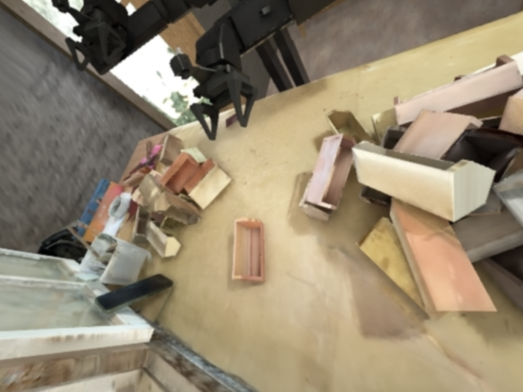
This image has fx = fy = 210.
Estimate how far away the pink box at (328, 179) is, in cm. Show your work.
Physical size ≈ 12.2 cm
Edge pixels: (320, 205), (343, 133)
Size in pixels = √((343 - 320)² + (205 - 133)²) = 76 px
Distance = focal length × physical size / size in pixels = 210 × 12.2 / 76 = 33.7 cm
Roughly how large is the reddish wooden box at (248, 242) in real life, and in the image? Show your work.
Physical size ≈ 12.7 cm
Edge pixels: (248, 218), (248, 282)
Size in pixels = 282 - 218 = 64 px
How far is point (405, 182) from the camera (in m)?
0.235
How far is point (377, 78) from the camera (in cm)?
48.9
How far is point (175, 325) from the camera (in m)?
0.503
